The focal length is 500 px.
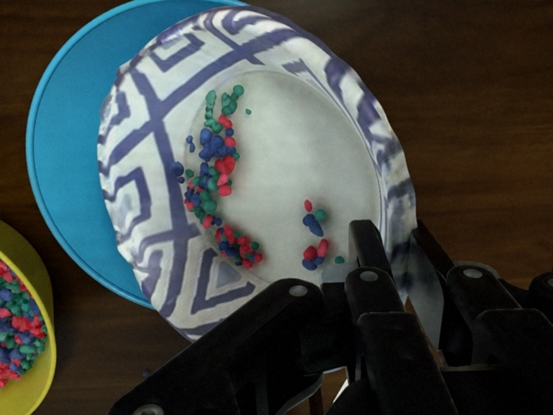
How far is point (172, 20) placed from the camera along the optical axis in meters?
0.25

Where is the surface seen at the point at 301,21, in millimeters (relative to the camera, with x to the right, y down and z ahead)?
(15, -110, 295)

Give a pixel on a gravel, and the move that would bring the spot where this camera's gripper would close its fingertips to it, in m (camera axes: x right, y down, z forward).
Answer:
(229, 150), offset (-0.058, -0.039, 0.056)

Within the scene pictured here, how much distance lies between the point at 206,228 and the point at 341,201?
0.07 meters

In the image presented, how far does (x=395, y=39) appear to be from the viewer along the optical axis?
29.9 centimetres

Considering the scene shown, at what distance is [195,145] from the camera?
0.24m

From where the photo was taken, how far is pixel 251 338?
10.3 centimetres

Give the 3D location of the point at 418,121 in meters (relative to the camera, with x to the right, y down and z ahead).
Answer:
(0.091, -0.055, 0.318)

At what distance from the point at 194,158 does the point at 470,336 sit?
0.525ft

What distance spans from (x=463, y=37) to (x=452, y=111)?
4.4 centimetres

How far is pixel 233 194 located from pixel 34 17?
0.17 meters

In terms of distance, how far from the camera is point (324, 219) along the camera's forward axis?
21.6 cm

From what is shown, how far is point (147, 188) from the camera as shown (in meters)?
0.24

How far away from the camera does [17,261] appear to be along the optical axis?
0.29m

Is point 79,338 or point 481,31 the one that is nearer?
point 481,31

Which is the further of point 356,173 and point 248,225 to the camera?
point 248,225

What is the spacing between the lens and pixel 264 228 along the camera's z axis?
0.777ft

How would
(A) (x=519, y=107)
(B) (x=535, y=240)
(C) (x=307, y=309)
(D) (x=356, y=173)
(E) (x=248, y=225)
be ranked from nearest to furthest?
(C) (x=307, y=309)
(D) (x=356, y=173)
(E) (x=248, y=225)
(A) (x=519, y=107)
(B) (x=535, y=240)
